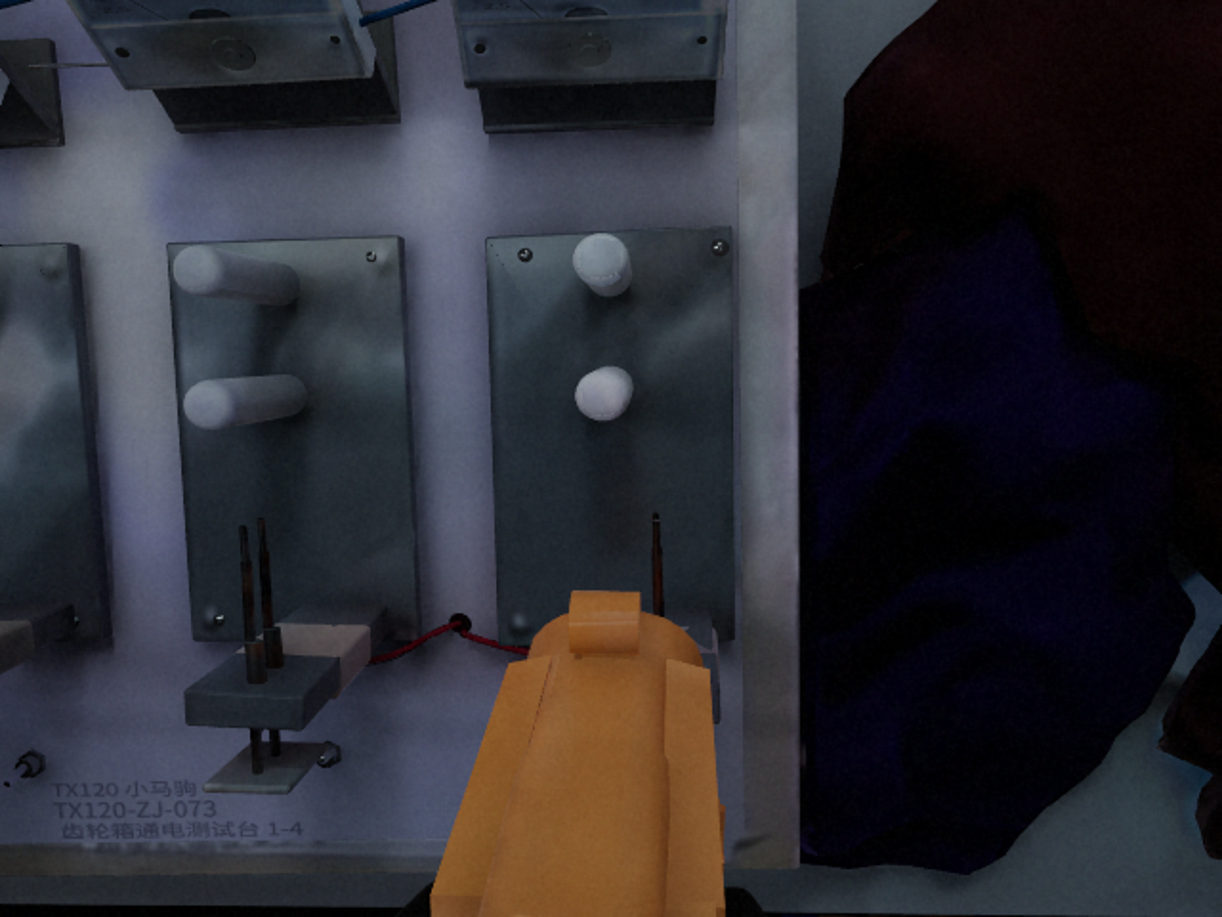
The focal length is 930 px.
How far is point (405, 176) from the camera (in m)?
0.28
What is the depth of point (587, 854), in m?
0.08
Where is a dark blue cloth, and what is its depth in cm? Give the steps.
Location: (1012, 570)
Edge pixels: (995, 208), (998, 859)
Span in the image = sqrt((998 - 995)**2 + (859 - 208)**2) = 651 px
True span ~ 23.5 cm
Depth = focal length * true span / span in the image = 930 * 23.5 / 651 = 33.6 cm
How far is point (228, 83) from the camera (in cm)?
24.5
